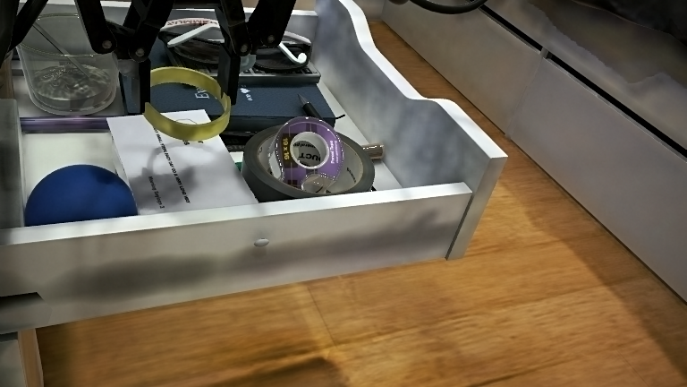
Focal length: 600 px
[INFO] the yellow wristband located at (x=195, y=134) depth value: 37.8cm.
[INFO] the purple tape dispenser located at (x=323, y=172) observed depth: 44.1cm.
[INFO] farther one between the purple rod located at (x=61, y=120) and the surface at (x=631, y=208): The surface at (x=631, y=208).
